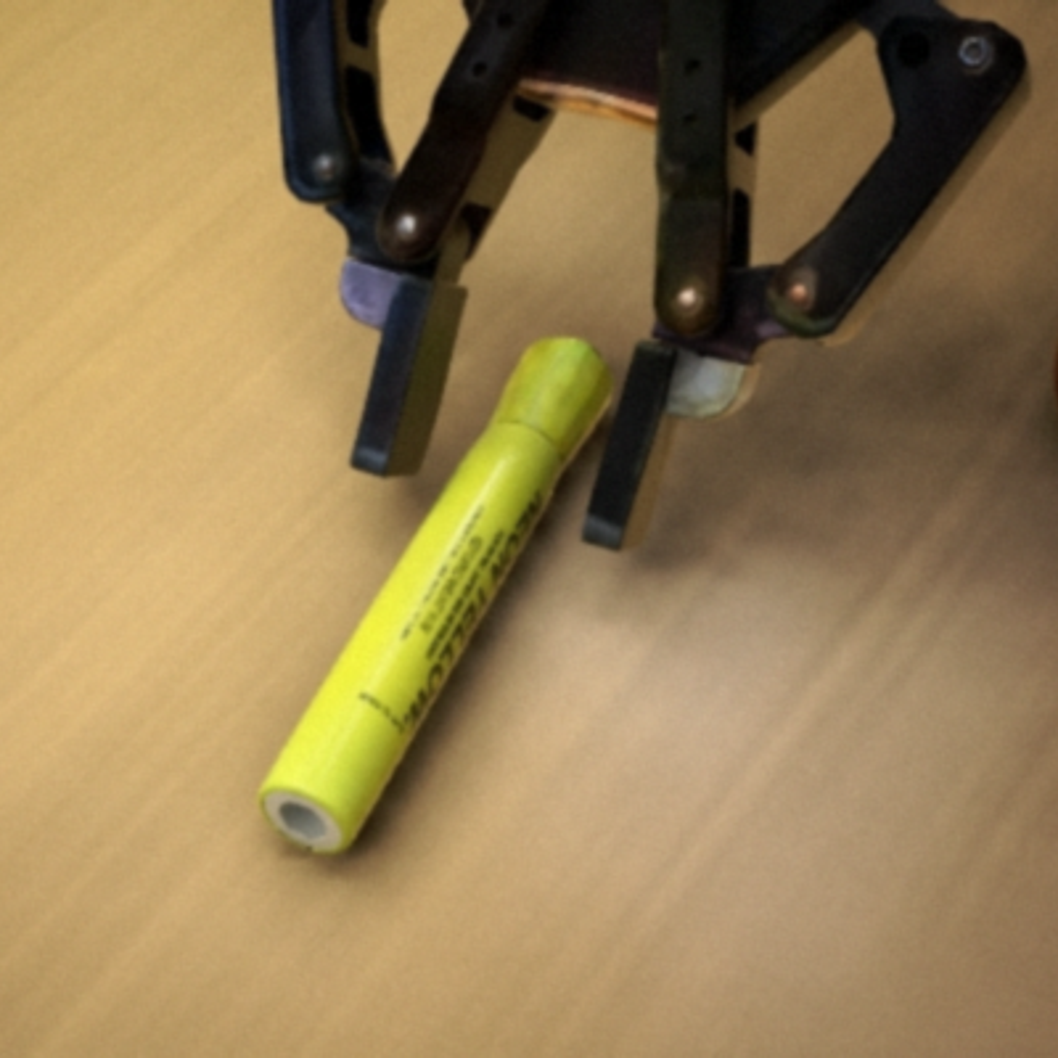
The real width of the yellow marker at pixel [387, 644] is roughly 1.7 cm.
The depth of the yellow marker at pixel [387, 644] is 39.2 cm.
